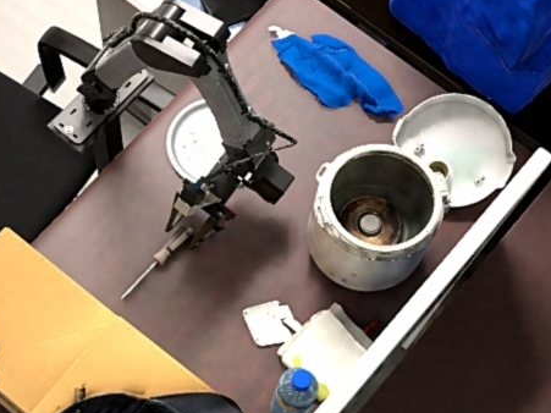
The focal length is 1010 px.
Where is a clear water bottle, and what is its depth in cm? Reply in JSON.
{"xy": [288, 405], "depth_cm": 159.0}
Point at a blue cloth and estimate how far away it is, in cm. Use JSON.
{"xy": [313, 64], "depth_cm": 193.1}
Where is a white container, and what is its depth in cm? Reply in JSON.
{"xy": [374, 249], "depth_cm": 162.3}
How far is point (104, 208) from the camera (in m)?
1.859
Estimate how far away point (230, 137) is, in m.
1.650
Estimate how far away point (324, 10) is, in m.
1.982
